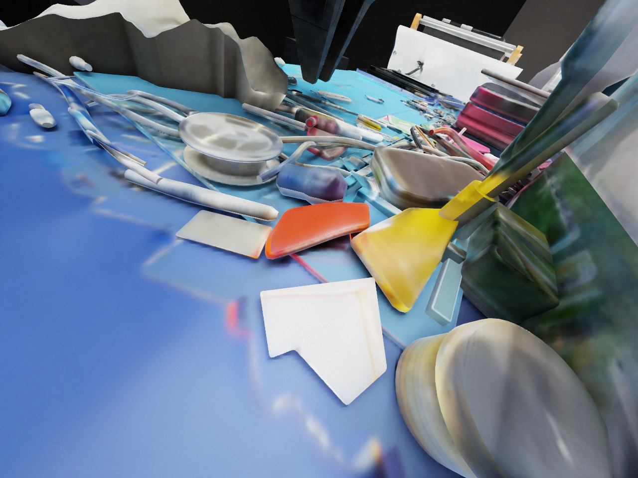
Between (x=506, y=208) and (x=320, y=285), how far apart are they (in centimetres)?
11.0

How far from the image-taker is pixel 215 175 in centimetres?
9.1

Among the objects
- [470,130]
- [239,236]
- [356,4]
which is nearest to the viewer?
[239,236]

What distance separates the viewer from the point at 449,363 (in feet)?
0.14

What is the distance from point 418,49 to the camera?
47.8cm

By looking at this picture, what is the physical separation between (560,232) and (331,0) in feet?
0.55

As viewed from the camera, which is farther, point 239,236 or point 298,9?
point 298,9

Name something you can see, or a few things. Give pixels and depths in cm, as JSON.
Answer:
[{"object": "dark green block", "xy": [499, 287], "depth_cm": 7.8}, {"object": "white cables", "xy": [133, 115], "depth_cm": 9.9}]

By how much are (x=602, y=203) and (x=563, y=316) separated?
0.05 metres

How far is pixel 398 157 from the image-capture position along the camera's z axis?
120 mm

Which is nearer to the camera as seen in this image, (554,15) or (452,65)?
(452,65)

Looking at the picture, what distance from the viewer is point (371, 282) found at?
0.242 ft

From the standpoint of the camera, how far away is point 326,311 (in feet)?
0.21

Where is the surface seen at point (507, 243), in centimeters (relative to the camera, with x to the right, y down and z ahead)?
(7.4, 0.2, 8.3)

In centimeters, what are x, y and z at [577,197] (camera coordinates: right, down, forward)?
(11.7, -1.9, 9.5)

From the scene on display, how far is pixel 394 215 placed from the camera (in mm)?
100

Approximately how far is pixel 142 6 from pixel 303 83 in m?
0.16

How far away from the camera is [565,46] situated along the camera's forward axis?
0.79 meters
